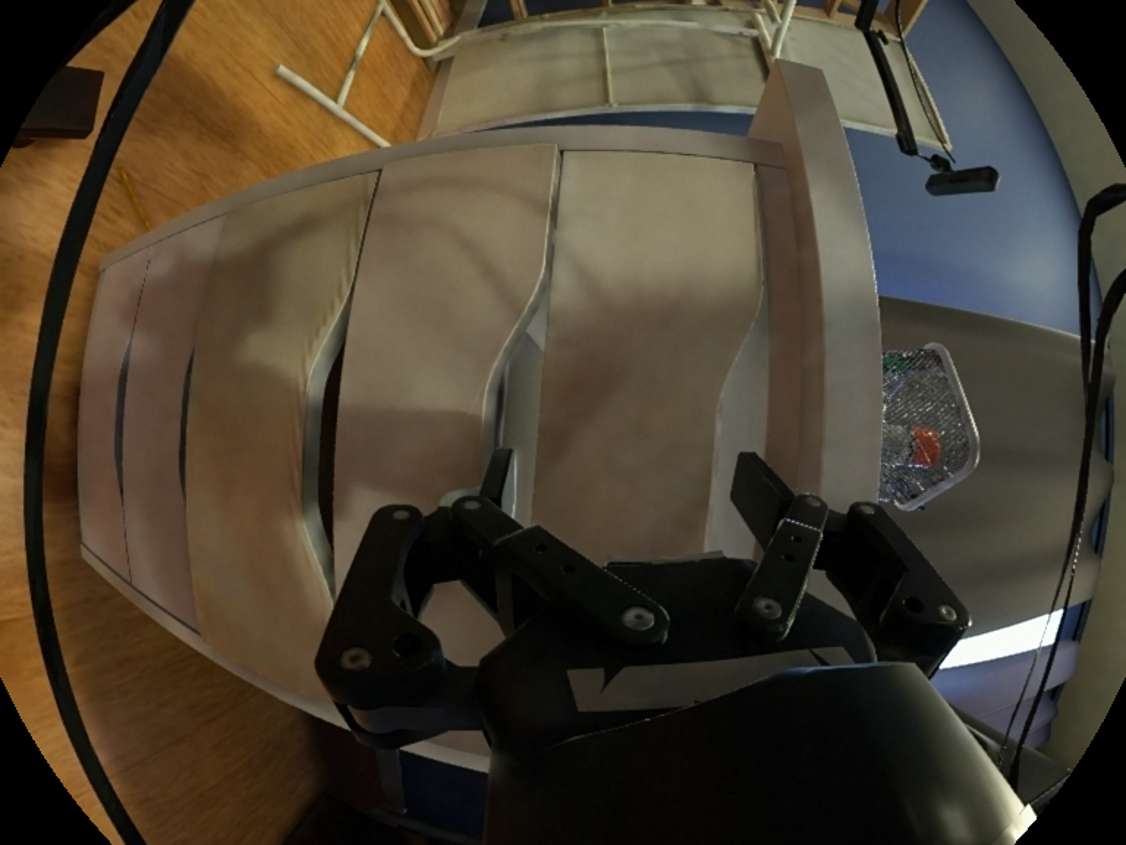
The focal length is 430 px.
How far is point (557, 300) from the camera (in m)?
0.187
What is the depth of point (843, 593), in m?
0.106
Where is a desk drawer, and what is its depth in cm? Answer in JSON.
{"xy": [109, 319], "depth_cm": 25.1}
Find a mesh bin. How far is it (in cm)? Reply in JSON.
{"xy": [968, 465], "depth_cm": 17.4}
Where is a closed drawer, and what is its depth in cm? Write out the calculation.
Location: (610, 424)
Edge pixels: (544, 351), (731, 368)
Apparent size = sqrt((731 - 544)**2 + (368 - 351)**2) = 188 px
True size ~ 8.3 cm
Depth = focal length * true size / apparent size = 430 * 8.3 / 188 = 19.0 cm
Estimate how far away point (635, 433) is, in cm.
18.1
